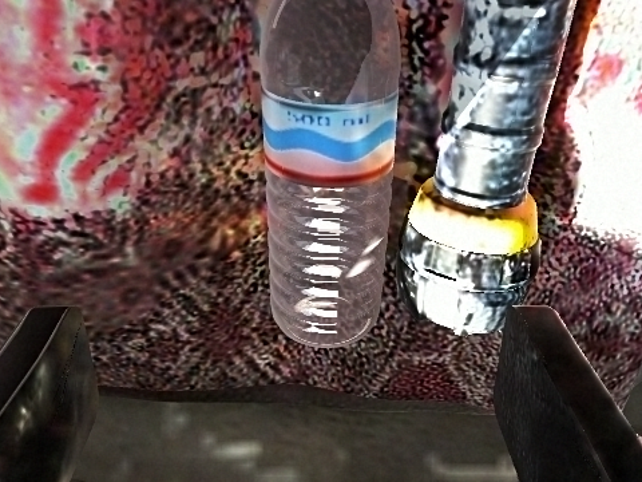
What depth would a depth sensor at the camera report for pixel (474, 430) in m? Roughly 0.466 m from the viewpoint.
What depth would a depth sensor at the camera report for the clear plastic bottle at (314, 280) in m? Roughly 0.288 m from the viewpoint.
What depth would a depth sensor at the camera report for pixel (622, 46) in m? Roughly 0.257 m from the viewpoint.
